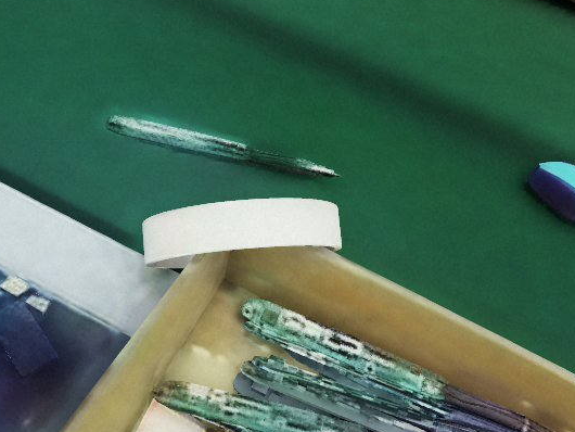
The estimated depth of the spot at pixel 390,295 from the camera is 25 centimetres.
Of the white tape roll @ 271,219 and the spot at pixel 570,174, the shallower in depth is the white tape roll @ 271,219.
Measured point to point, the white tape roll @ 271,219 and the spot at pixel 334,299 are 5 centimetres apart.
